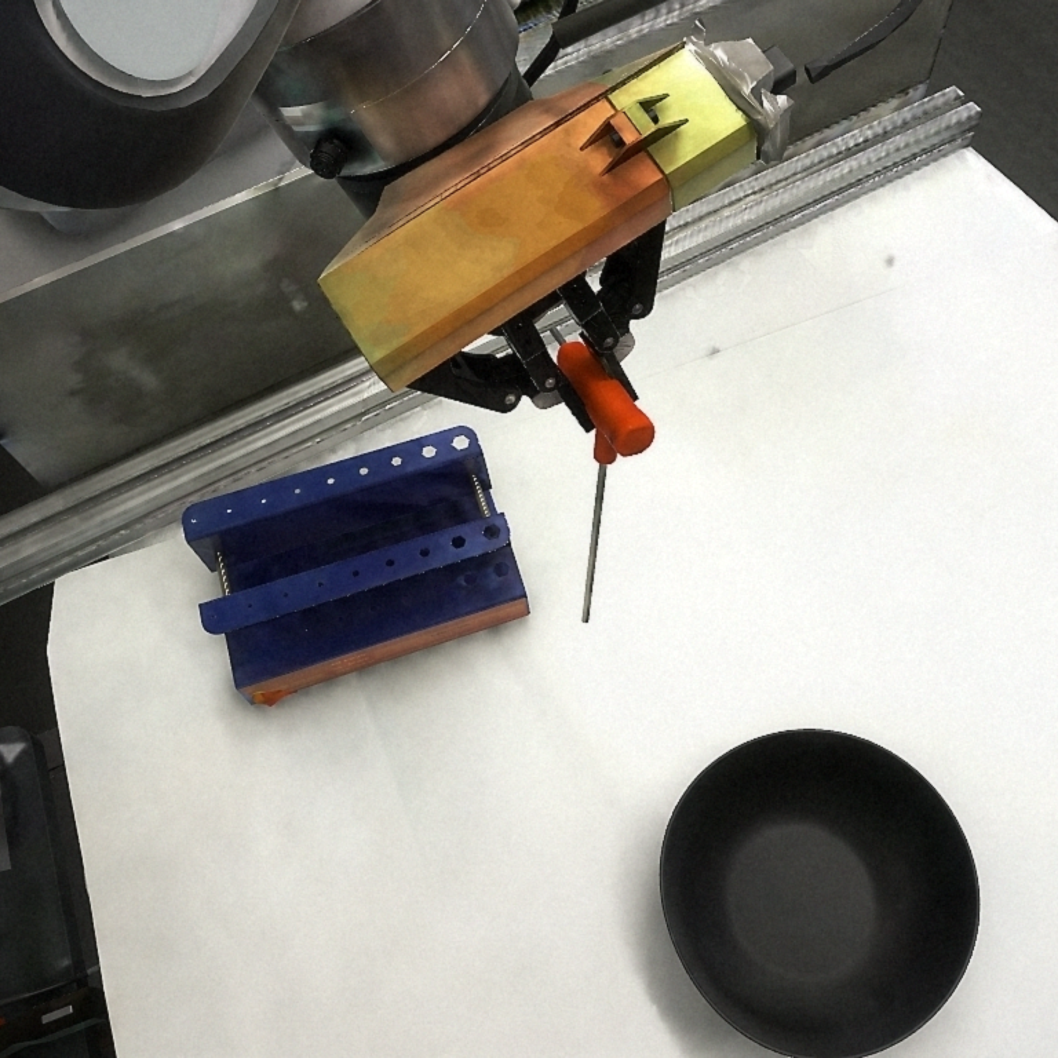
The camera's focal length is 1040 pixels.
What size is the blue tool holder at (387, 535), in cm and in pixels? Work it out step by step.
True size ≈ 19.0 cm
Opposite edges: (199, 615), (504, 514)
Size in pixels = √((504 - 199)² + (615 - 514)²) = 321 px
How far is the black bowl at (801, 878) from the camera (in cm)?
57.2
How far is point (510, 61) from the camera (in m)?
0.330
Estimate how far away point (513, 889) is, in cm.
62.3
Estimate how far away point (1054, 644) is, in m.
0.697
